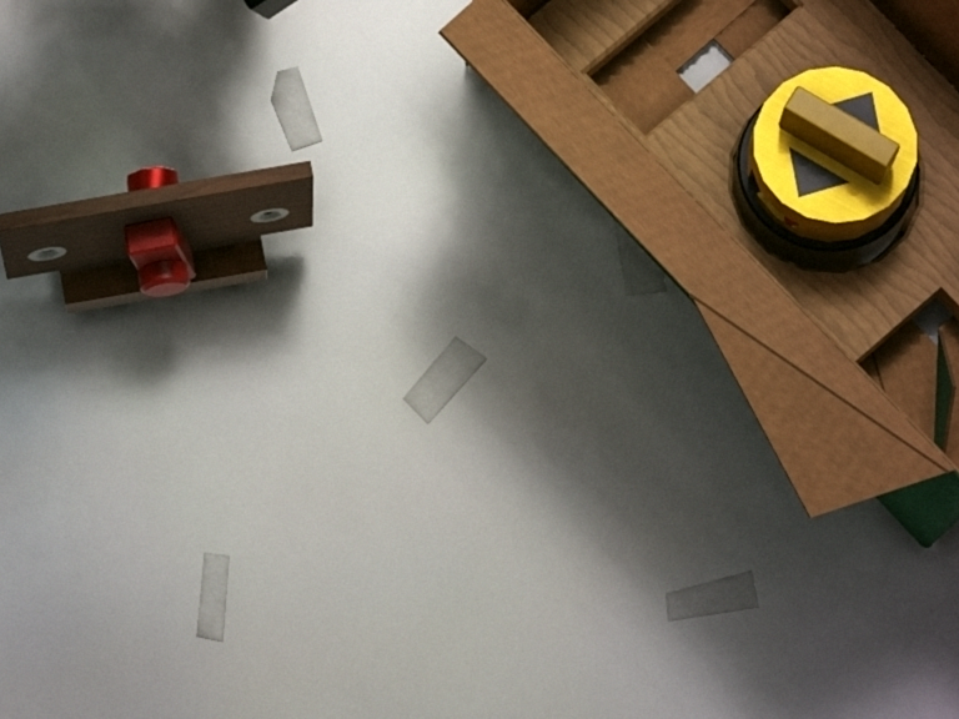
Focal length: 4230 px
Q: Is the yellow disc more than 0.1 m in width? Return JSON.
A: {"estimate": false}
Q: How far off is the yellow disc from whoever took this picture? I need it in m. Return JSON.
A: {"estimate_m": 1.40}
